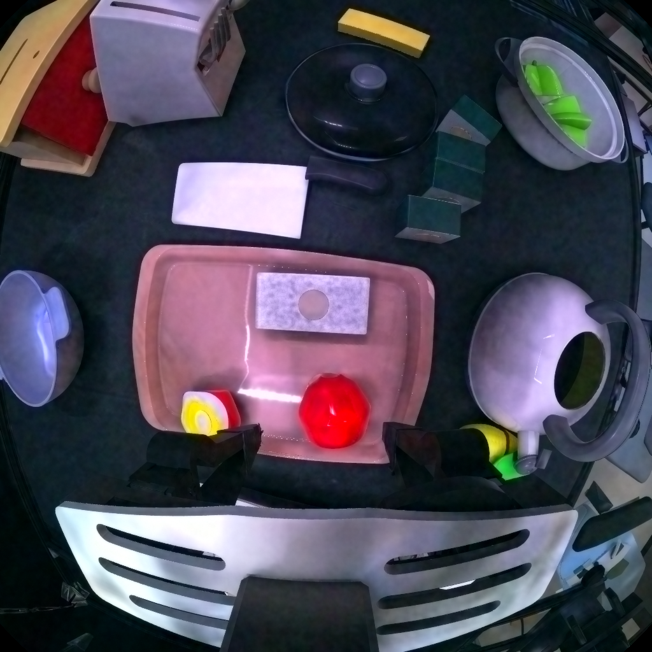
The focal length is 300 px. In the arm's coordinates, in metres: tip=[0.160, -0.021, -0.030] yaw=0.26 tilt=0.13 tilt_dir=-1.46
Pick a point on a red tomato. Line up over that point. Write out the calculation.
Red tomato: pixel (335, 414)
Where the gripper would land: (323, 417)
Gap right in the picture ≈ 0.008 m
Gap up in the picture ≈ 0.002 m
Picture right, in the arm's axes = (cos(yaw), sin(yaw)) = (cos(0.26), sin(0.26)) = (0.966, 0.257)
Picture up, in the arm's axes = (-sin(yaw), cos(yaw)) = (-0.257, 0.966)
Move = gap right · picture right + gap up · picture up = 0.008 · (0.966, 0.257) + 0.002 · (-0.257, 0.966) = (0.007, 0.004) m
New position = tip + move = (0.160, -0.021) + (0.007, 0.004) = (0.167, -0.017) m
Distance to move = √(0.007² + 0.004²) = 0.008 m
Already lined up (within 0.02 m)? 0.008 < 0.02, so yes
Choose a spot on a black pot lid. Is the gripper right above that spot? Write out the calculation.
Black pot lid: pixel (375, 122)
Where the gripper would land: (323, 417)
Gap right in the picture ≈ 0.037 m
Gap up in the picture ≈ 0.205 m
Picture right, in the arm's axes = (cos(yaw), sin(yaw)) = (cos(0.26), sin(0.26)) = (0.966, 0.257)
Picture up, in the arm's axes = (-sin(yaw), cos(yaw)) = (-0.257, 0.966)
Move = gap right · picture right + gap up · picture up = 0.037 · (0.966, 0.257) + 0.205 · (-0.257, 0.966) = (-0.017, 0.208) m
New position = tip + move = (0.160, -0.021) + (-0.017, 0.208) = (0.143, 0.187) m
Distance to move = √((-0.017)² + 0.208²) = 0.209 m
Lined up (within 0.02 m)? 0.209 ≥ 0.02, so no
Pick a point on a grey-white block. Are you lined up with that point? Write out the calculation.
Grey-white block: pixel (317, 292)
Where the gripper would land: (323, 417)
Gap right in the picture ≈ -0.003 m
Gap up in the picture ≈ 0.082 m
Picture right, in the arm's axes = (cos(yaw), sin(yaw)) = (cos(0.26), sin(0.26)) = (0.966, 0.257)
Picture up, in the arm's axes = (-sin(yaw), cos(yaw)) = (-0.257, 0.966)
Move = gap right · picture right + gap up · picture up = -0.003 · (0.966, 0.257) + 0.082 · (-0.257, 0.966) = (-0.024, 0.078) m
New position = tip + move = (0.160, -0.021) + (-0.024, 0.078) = (0.136, 0.057) m
Distance to move = √((-0.024)² + 0.078²) = 0.082 m
Lined up (within 0.02 m)? 0.082 ≥ 0.02, so no
